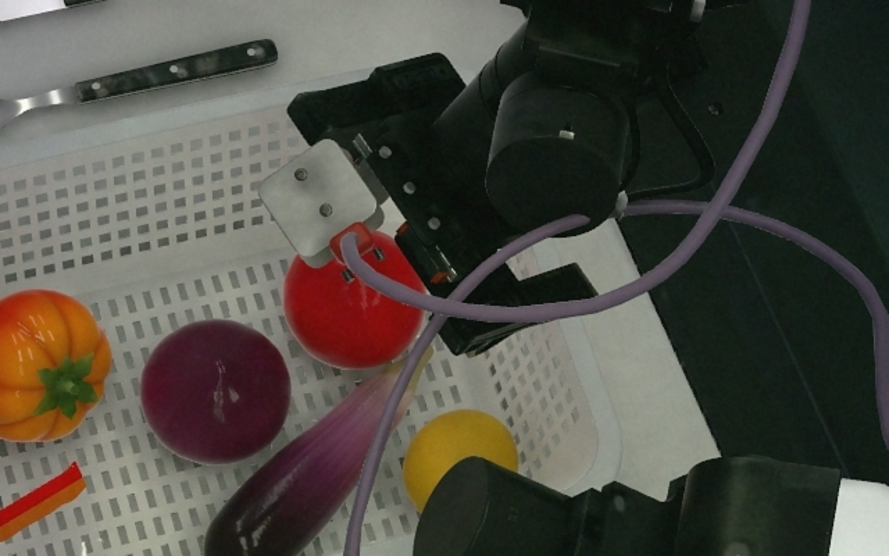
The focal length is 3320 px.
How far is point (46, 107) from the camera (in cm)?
183.6
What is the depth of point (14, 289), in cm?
176.9
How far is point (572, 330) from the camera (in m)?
1.69
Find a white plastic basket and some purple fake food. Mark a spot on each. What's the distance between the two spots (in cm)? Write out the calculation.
White plastic basket: at (215, 117), depth ≈ 172.2 cm
Purple fake food: at (227, 363), depth ≈ 169.9 cm
Offset in the image plane ≈ 12.7 cm
Depth offset = 172.2 − 169.9 = 2.3 cm
Straight-line distance = √(offset in the image plane² + depth offset²) = √(12.7² + 2.3²) = 12.9 cm
